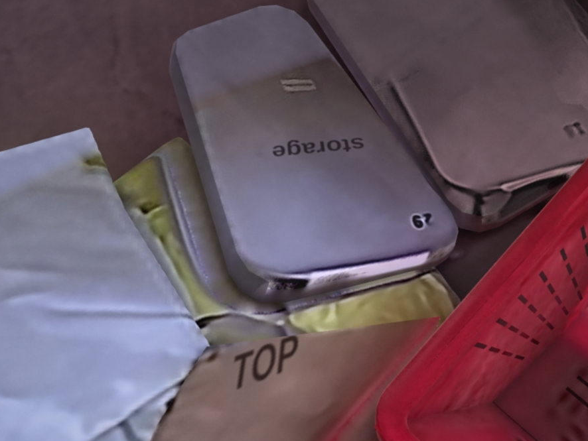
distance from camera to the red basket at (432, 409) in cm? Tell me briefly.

Estimated at 74.1 cm.

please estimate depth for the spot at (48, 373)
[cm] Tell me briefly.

Roughly 74.2 cm.

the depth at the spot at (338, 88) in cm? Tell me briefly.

Somewhere near 95.2 cm.

